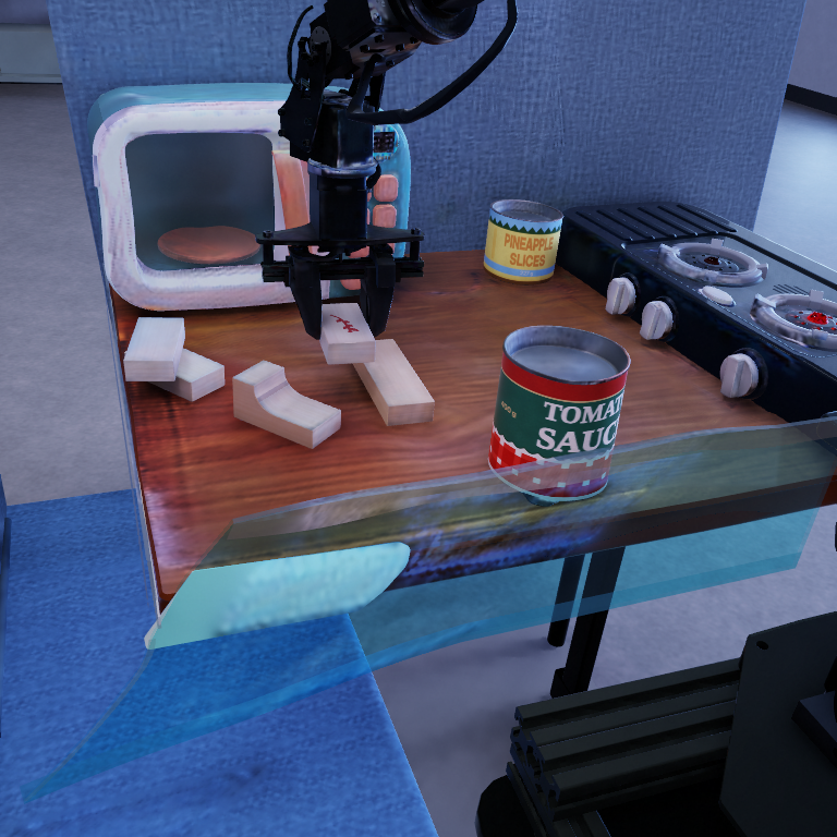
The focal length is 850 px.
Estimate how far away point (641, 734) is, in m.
0.34
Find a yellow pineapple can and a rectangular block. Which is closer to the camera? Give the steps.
Yellow pineapple can: at (530, 250), depth: about 73.3 cm
Rectangular block: at (341, 331), depth: about 52.5 cm
Depths: 52.5 < 73.3
Closer: rectangular block
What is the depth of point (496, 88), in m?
0.75
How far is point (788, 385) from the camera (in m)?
0.57
